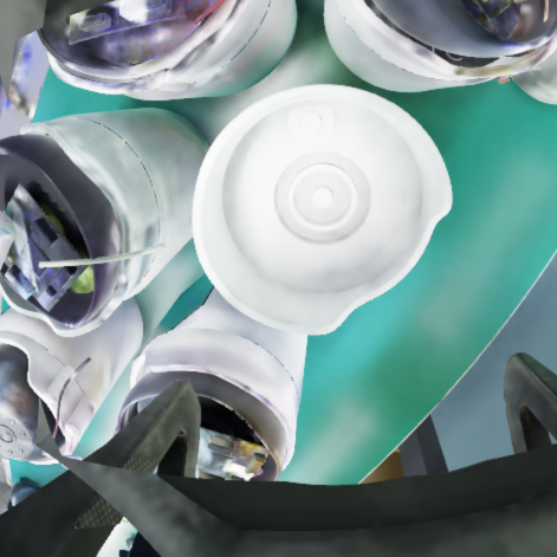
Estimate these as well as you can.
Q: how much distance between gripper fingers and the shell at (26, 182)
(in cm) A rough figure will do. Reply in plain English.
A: Roughly 13 cm.
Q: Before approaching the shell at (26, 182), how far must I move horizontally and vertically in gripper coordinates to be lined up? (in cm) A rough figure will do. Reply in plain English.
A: Go 11 cm left and 5 cm up.
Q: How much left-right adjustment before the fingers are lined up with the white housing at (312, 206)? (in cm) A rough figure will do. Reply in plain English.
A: Just about 1 cm left.
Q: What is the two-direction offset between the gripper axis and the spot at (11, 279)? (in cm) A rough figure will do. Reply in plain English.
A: That's 13 cm left and 2 cm up.
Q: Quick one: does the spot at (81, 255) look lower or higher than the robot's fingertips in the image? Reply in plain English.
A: The spot at (81, 255) is higher in the image.
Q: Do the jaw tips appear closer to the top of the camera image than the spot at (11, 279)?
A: No.
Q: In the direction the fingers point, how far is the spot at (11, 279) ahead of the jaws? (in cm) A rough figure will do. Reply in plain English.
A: 2 cm.
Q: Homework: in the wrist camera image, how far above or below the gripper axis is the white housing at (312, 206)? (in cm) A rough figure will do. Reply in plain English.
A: Moving 2 cm up aligns it.
